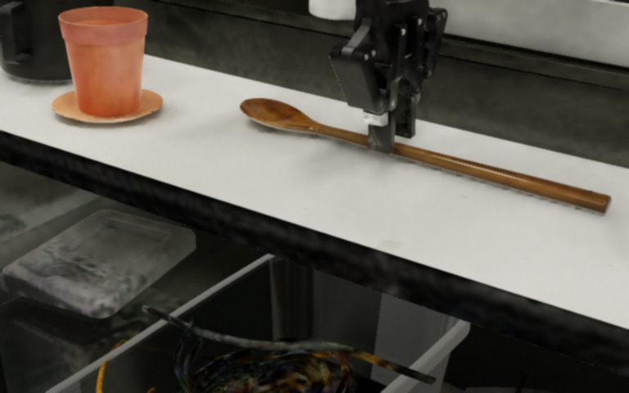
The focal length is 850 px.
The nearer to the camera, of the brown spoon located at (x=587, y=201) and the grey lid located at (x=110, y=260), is the brown spoon.
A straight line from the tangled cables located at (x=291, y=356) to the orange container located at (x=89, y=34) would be 0.391 m long.
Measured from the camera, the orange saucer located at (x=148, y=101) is 0.797 m away.
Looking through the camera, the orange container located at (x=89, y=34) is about 0.716 m away.
